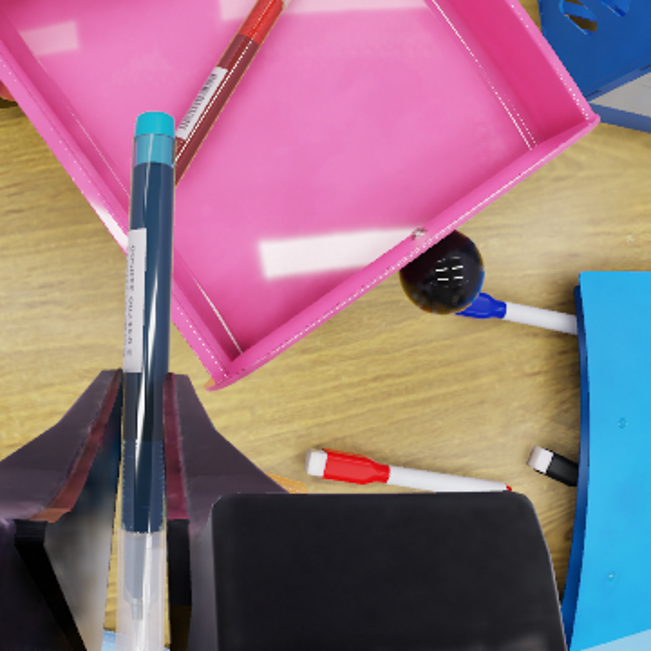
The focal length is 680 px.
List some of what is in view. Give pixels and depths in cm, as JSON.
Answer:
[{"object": "red pen", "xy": [190, 125], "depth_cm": 22.7}, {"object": "dark blue pen", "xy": [143, 198], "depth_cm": 14.4}]

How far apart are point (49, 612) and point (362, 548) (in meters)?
0.054

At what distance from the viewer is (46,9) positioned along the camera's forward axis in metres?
0.225

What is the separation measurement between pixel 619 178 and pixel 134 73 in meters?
0.271

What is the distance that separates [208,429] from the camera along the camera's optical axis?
10.8cm

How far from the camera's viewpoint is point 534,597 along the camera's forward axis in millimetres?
37

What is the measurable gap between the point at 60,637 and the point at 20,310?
0.243m

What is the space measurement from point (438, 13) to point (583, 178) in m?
0.144

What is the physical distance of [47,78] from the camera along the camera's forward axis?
22.5 centimetres

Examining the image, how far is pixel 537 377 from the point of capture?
353 millimetres

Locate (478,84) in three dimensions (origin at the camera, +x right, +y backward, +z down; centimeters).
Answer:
(6.5, -26.3, -9.7)

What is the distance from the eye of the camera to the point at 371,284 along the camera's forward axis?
20.7cm

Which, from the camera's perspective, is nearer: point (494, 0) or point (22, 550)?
point (22, 550)

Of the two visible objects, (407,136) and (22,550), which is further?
(407,136)

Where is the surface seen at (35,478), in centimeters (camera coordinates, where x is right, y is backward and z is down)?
(-3.7, -8.0, 2.0)

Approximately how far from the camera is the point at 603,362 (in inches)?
12.99

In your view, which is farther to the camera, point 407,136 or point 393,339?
point 393,339

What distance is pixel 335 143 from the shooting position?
25.0cm
